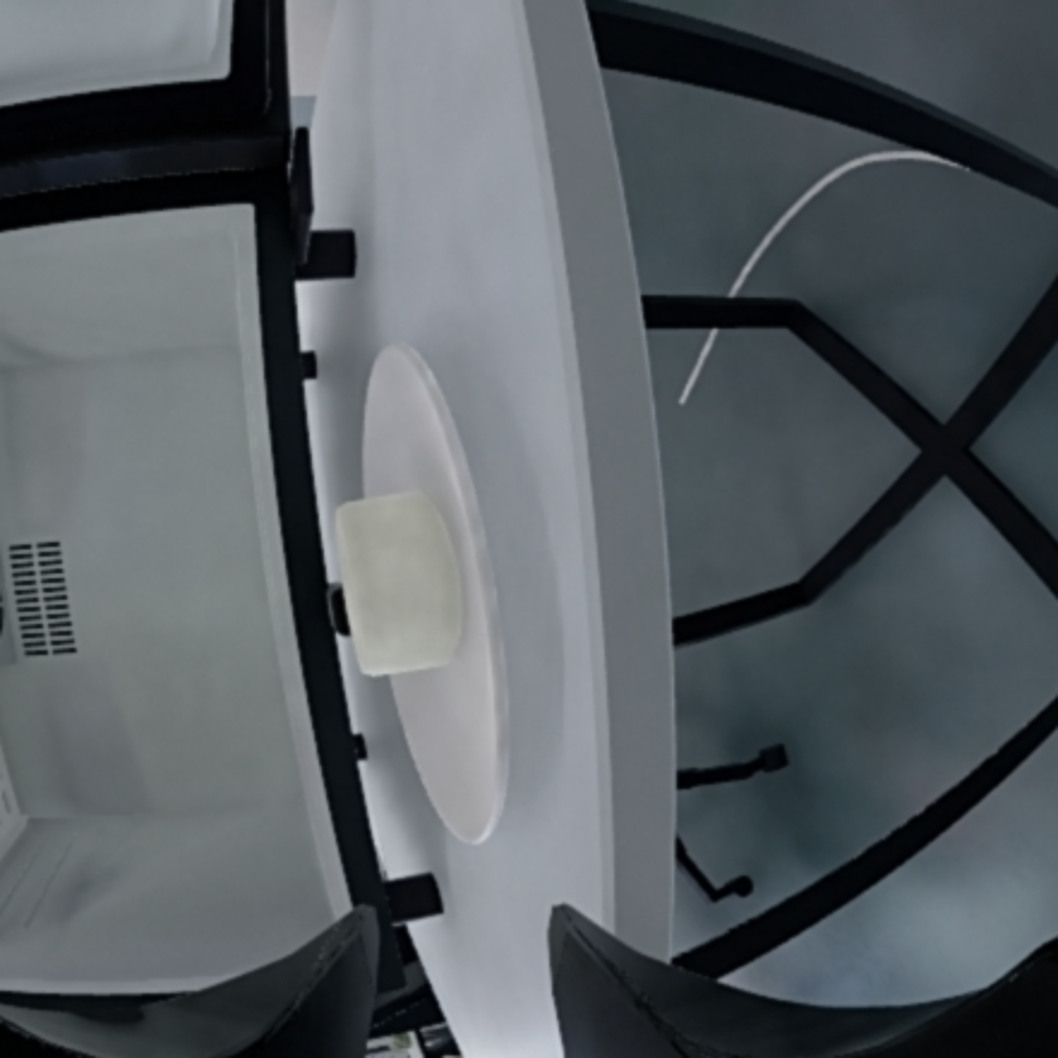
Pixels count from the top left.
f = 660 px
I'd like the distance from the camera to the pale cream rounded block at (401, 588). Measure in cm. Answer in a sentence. In camera coordinates, the pale cream rounded block at (401, 588) has a depth of 17.6 centimetres.
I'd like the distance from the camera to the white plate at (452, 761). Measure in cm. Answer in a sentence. In camera coordinates, the white plate at (452, 761) has a depth of 19.9 centimetres.
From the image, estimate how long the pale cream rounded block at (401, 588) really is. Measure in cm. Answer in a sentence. The length of the pale cream rounded block at (401, 588) is about 5.3 centimetres.
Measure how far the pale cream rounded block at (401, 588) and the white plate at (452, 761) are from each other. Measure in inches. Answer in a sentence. A straight line from the pale cream rounded block at (401, 588) to the white plate at (452, 761) would be 2.8 inches long.
